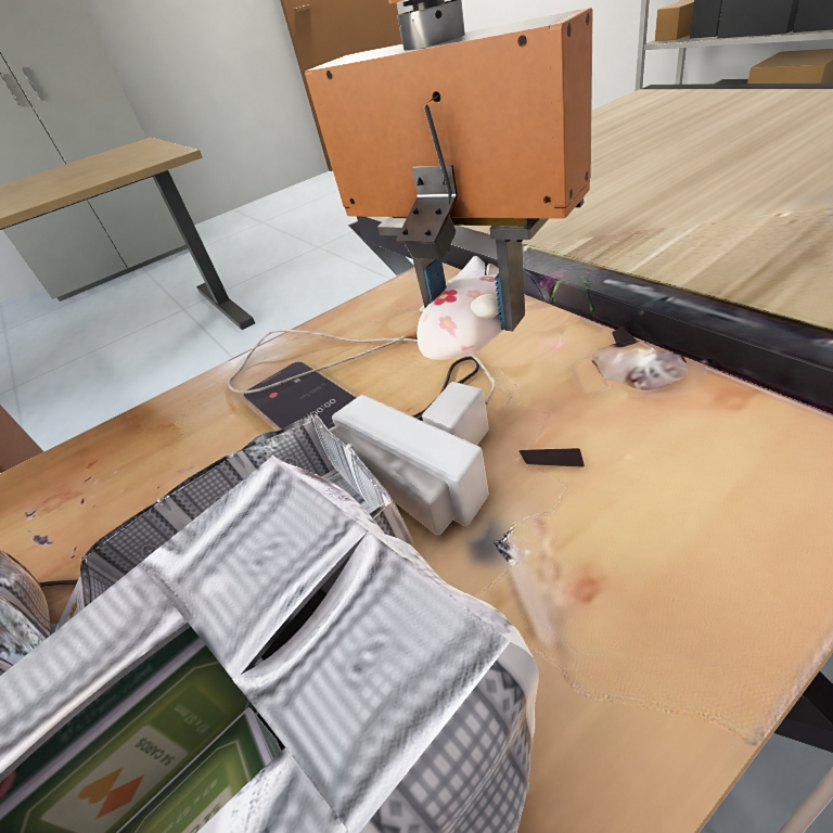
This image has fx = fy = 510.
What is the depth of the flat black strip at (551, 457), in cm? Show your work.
Real size ≈ 4.6 cm
Endpoints: (522, 457), (582, 457)
Apparent size = 582 − 522 = 60 px
Depth = focal length × real size / apparent size = 510 × 4.6 / 60 = 39.1 cm
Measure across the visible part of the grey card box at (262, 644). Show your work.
Real size ≈ 15.3 cm
Endpoints: (39, 644), (526, 644)
Apparent size = 526 − 39 = 487 px
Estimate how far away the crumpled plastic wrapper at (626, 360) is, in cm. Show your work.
Real size ≈ 8.4 cm
Endpoints: (595, 351), (682, 377)
Apparent size = √((682 − 595)² + (377 − 351)²) = 91 px
Depth = focal length × real size / apparent size = 510 × 8.4 / 91 = 47.1 cm
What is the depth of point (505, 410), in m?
0.466
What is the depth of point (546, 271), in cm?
60.0
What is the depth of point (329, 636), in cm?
15.6
